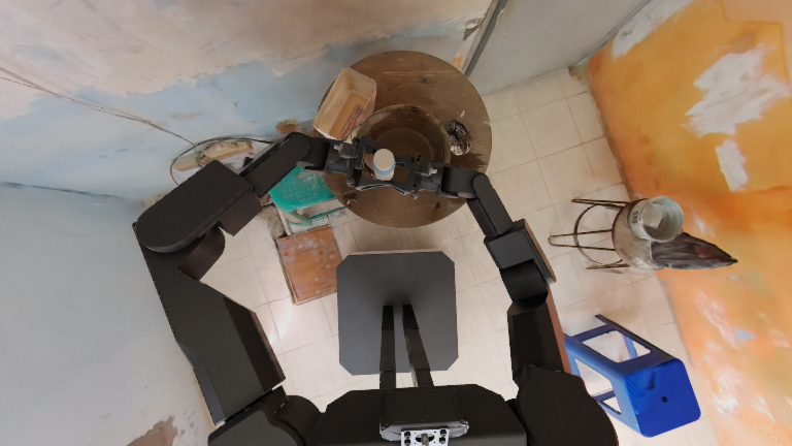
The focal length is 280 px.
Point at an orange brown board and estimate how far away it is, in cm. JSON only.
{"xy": [309, 256], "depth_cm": 164.0}
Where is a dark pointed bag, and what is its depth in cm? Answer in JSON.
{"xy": [674, 249], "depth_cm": 116.9}
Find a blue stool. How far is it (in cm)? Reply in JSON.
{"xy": [661, 380], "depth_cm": 119.3}
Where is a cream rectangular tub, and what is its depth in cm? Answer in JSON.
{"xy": [345, 93], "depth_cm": 87.7}
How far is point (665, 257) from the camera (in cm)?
119.8
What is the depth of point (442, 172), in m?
0.67
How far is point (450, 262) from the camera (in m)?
1.42
